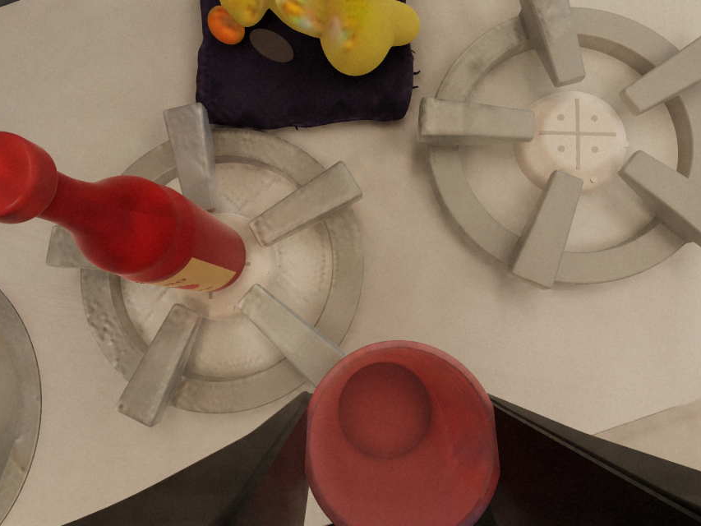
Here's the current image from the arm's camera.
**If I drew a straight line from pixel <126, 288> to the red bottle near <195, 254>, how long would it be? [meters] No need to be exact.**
The distance is about 0.09 m.

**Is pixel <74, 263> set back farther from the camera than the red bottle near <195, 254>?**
yep

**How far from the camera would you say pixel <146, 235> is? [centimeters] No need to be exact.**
The depth is 11 cm.

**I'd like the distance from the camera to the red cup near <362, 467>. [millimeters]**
Close to 121 mm.

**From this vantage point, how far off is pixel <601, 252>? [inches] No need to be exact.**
Maybe 7 in.

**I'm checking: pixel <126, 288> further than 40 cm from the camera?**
nope

